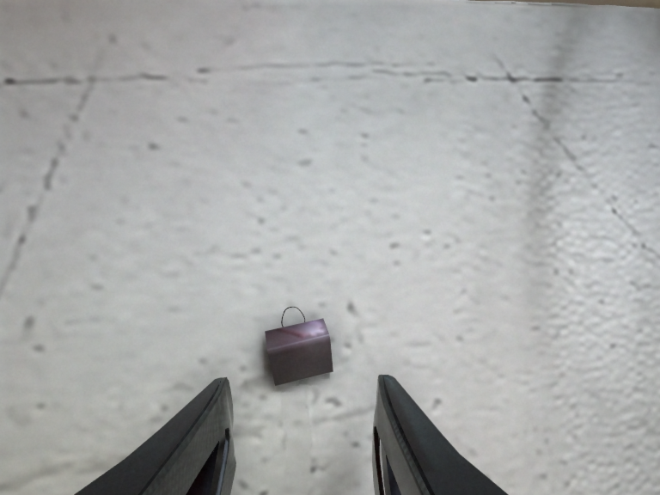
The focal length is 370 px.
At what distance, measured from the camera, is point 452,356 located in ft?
0.428

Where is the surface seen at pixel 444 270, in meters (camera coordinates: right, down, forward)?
(0.041, 0.008, 0.132)

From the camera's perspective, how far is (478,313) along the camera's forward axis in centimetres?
13.3

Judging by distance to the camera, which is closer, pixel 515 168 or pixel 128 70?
pixel 128 70

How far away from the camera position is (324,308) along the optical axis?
4.88 inches

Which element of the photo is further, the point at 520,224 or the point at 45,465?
the point at 520,224

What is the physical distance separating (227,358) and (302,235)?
0.047m

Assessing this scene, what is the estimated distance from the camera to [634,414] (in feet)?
0.464

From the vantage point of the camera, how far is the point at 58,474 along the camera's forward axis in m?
0.109

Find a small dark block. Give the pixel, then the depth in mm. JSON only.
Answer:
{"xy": [291, 346], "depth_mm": 110}

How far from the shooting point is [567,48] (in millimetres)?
145

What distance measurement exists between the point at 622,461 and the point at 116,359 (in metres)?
0.184

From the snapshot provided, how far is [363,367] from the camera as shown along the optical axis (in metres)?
0.125

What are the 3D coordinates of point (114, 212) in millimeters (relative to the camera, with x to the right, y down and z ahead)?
(-67, -11, 115)

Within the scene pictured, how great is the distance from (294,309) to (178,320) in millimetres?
37

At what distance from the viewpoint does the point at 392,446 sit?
2.81 inches

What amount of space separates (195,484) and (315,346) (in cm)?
4.5
